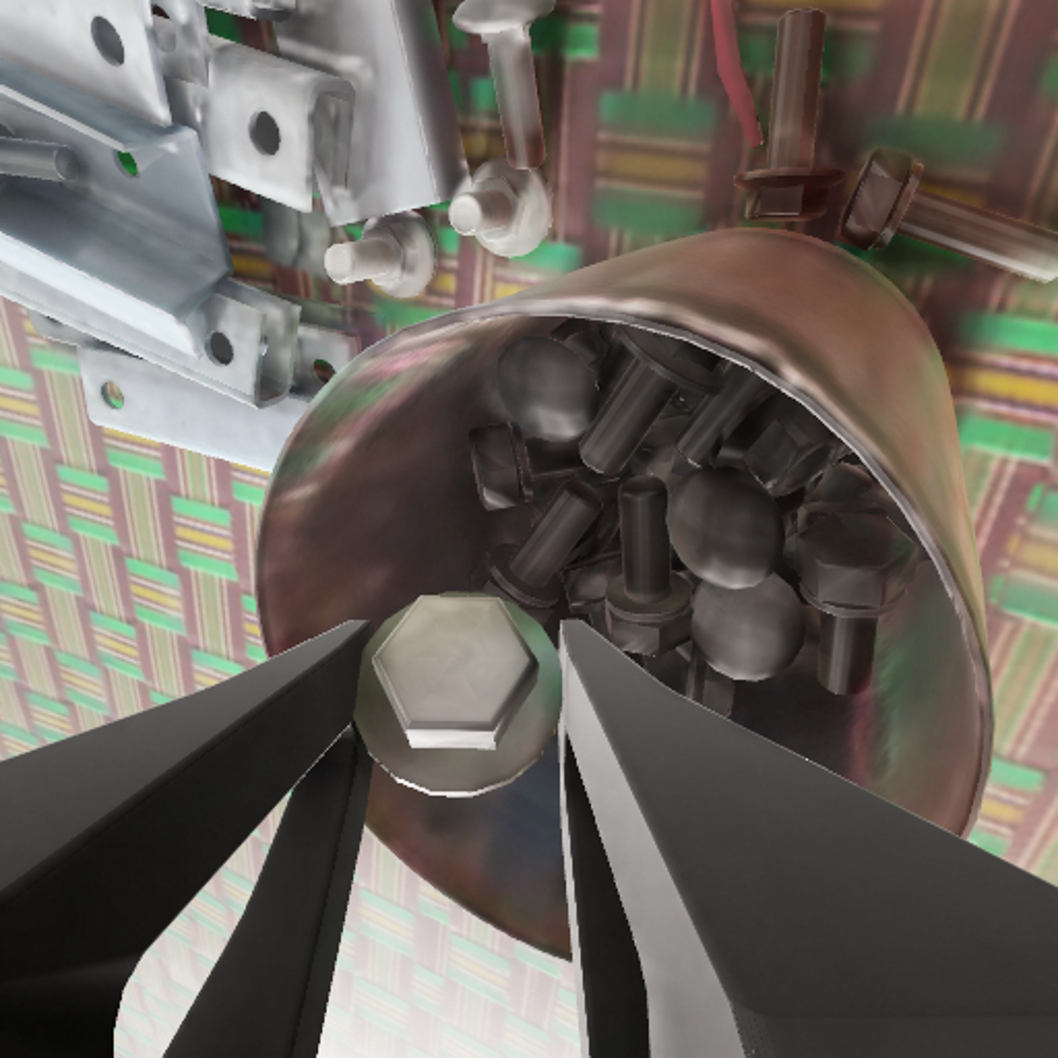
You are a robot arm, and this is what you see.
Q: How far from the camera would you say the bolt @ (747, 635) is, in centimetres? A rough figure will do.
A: Estimated at 16 cm.
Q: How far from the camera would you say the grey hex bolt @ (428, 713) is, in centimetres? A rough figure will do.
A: Estimated at 8 cm.
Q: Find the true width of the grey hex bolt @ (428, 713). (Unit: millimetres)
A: I'd estimate 24 mm.
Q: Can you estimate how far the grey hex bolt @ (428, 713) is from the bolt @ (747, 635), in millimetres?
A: ~97 mm
